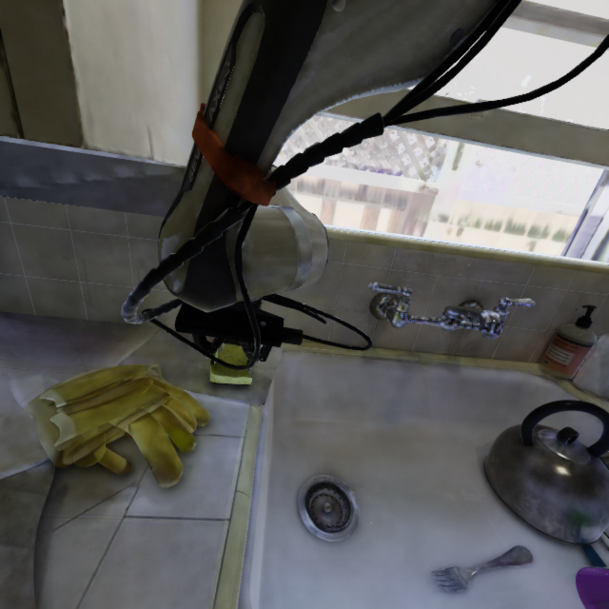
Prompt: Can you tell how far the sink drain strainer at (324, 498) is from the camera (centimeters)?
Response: 53.6 cm

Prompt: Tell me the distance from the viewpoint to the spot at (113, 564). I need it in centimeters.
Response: 25.6 cm

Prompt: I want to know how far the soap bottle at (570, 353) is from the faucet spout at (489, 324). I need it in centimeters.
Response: 44.0 cm

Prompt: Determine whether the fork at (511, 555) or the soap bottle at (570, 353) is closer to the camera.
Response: the fork

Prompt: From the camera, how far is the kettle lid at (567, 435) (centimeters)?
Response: 50.4 cm

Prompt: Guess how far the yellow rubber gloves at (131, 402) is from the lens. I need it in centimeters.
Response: 37.0 cm

